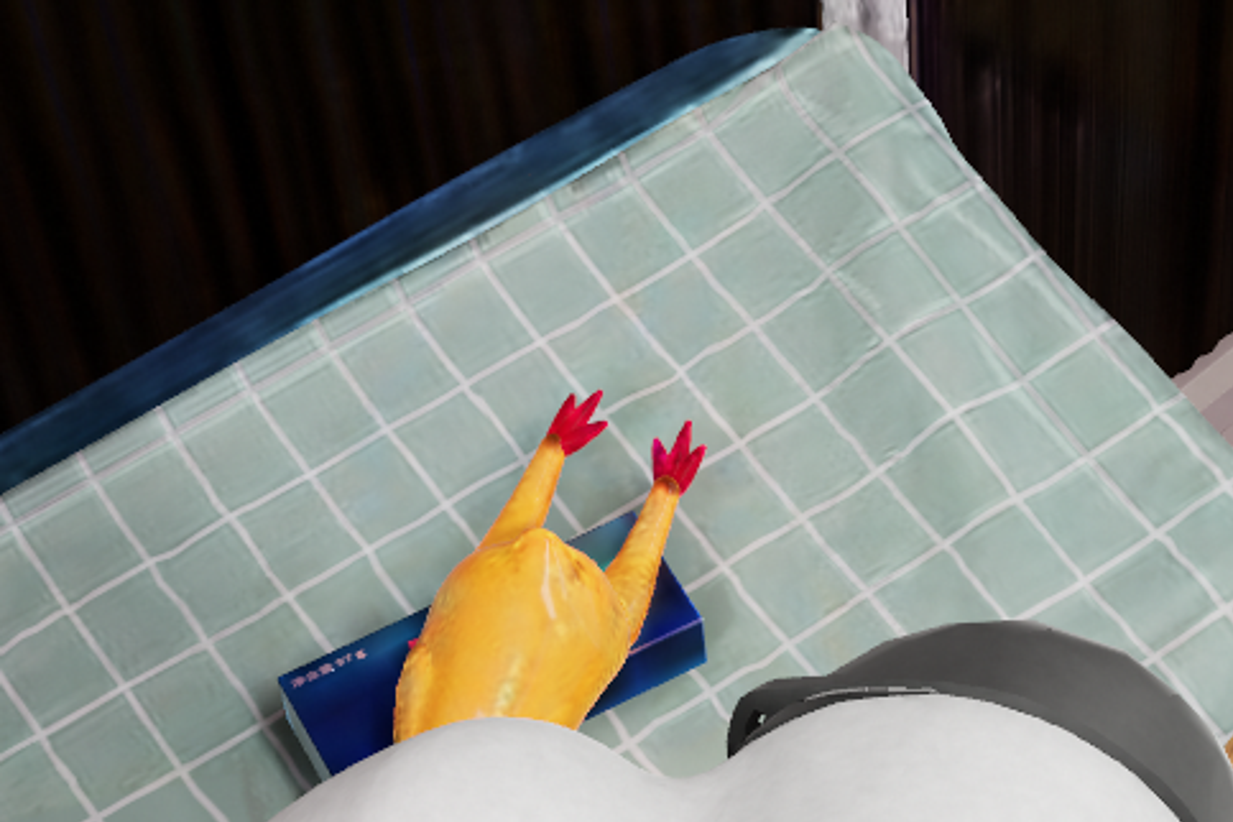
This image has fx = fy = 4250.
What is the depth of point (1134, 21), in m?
2.13
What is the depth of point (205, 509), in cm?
179.6
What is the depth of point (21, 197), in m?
2.06
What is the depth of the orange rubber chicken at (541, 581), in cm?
172.8
